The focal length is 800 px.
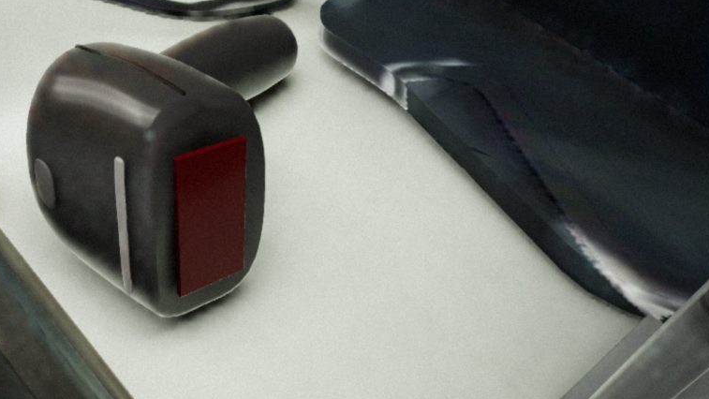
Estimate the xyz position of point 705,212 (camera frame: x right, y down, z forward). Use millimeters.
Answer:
(118, 4, 270)

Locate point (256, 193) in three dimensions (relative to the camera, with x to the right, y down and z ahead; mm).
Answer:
(-27, -2, 218)

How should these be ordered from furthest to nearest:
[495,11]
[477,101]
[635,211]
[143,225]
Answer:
[495,11] → [477,101] → [635,211] → [143,225]

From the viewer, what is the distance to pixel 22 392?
0.714 ft

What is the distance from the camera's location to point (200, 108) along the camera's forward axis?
0.643 ft

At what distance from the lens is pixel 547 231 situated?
0.259 m

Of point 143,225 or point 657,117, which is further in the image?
point 657,117

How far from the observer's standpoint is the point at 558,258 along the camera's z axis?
0.848 ft

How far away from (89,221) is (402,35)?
0.161 meters

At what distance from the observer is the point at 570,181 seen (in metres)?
0.273

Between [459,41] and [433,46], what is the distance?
12 mm

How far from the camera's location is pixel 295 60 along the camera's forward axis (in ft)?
1.029

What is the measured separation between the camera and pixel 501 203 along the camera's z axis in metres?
0.276

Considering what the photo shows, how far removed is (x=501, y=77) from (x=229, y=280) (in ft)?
0.468

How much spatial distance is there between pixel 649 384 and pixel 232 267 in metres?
0.116

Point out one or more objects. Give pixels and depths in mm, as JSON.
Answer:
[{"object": "black handheld barcode scanner", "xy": [149, 195], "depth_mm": 193}]

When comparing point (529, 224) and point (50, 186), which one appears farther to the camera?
point (529, 224)

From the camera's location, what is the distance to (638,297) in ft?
0.803
